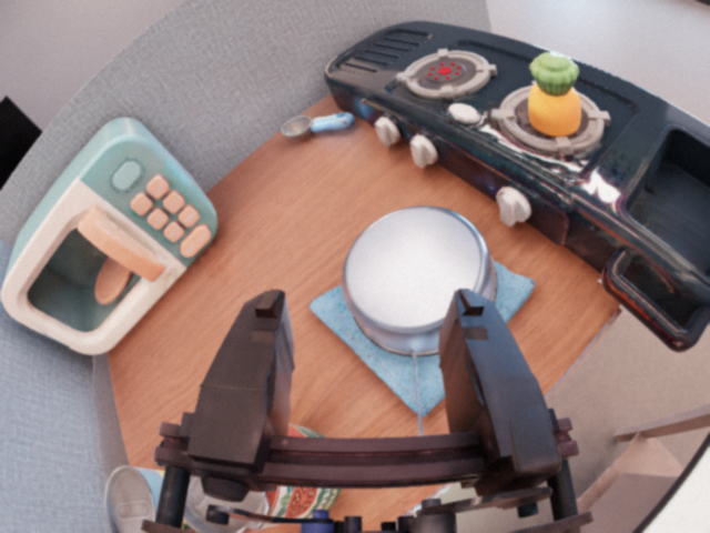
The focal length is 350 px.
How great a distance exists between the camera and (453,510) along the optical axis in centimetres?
5.0

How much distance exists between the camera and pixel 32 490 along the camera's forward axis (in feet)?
0.566

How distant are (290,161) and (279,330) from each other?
315 mm

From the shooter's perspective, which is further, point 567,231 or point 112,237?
point 112,237

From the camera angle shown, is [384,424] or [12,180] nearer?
[384,424]

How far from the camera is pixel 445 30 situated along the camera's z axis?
32.2cm

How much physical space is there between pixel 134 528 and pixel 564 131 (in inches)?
15.54

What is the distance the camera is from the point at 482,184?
0.240 meters

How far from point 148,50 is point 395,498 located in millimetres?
435

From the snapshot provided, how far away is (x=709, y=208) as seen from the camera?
0.158 metres

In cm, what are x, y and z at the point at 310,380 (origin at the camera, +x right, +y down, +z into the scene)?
(-3.1, 7.8, 23.0)

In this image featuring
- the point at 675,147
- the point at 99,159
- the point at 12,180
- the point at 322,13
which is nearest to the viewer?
the point at 675,147

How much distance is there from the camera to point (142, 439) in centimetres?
25.5

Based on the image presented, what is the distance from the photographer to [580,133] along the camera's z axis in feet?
0.634

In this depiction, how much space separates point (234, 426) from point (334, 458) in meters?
0.023

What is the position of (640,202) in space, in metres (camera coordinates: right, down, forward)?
(0.198, -0.044, 0.184)

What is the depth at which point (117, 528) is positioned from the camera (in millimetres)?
162
